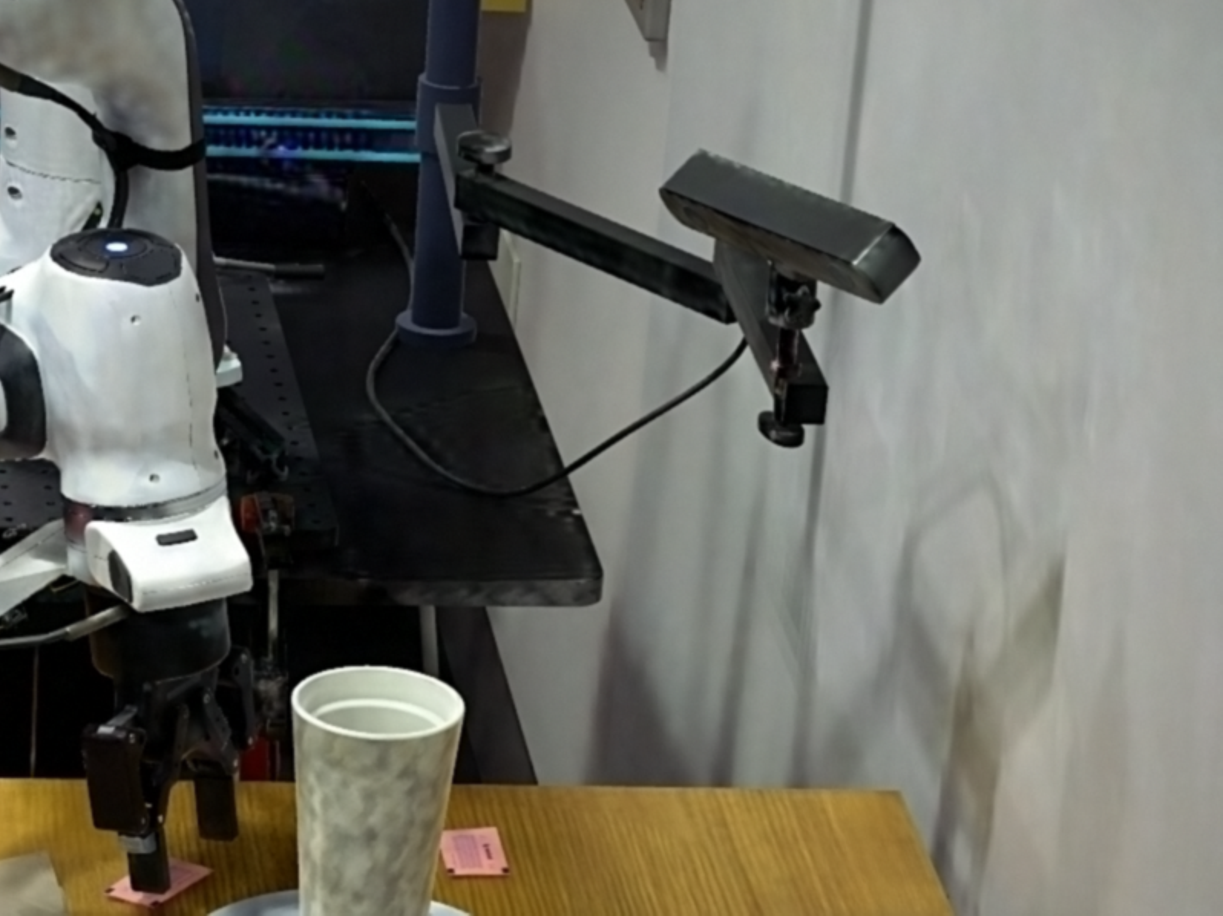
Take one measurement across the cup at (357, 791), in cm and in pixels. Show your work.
True size ≈ 8.0 cm
Opposite edges: (295, 791), (450, 791)
Size in pixels = 450 − 295 = 155 px
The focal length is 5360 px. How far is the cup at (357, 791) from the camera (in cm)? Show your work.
Distance = focal length × true size / size in pixels = 5360 × 8.0 / 155 = 276.6 cm
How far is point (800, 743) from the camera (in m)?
3.50
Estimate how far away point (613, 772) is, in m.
4.25
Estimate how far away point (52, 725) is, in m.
3.16
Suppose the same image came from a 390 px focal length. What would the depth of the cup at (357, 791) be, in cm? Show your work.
Distance = focal length × true size / size in pixels = 390 × 8.0 / 155 = 20.1 cm
